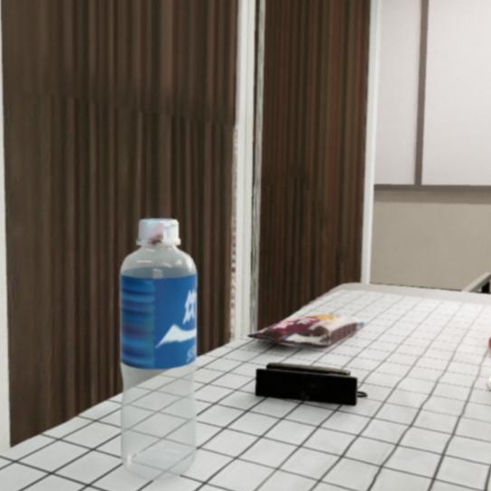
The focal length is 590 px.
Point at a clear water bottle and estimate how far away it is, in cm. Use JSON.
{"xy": [148, 328], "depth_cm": 44.1}
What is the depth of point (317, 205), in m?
1.569
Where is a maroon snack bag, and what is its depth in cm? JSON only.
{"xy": [328, 326], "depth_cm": 83.5}
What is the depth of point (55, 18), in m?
0.624
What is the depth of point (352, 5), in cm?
159.7
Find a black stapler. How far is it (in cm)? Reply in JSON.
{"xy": [282, 374], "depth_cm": 63.2}
